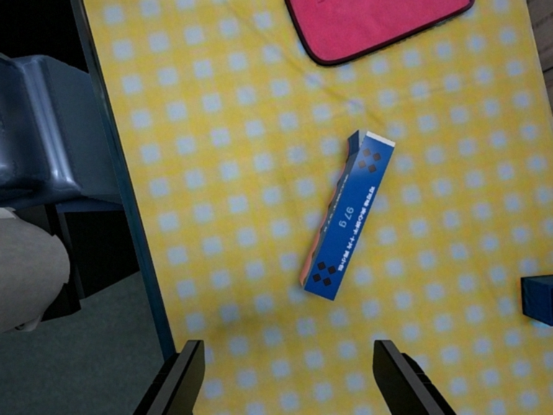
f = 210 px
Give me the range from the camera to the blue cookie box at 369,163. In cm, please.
30.2cm
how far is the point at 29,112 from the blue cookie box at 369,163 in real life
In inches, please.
22.2in
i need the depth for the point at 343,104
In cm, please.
34.7cm
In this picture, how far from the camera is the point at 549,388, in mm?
366mm
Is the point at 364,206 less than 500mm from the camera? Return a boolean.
true
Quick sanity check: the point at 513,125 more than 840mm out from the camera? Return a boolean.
false
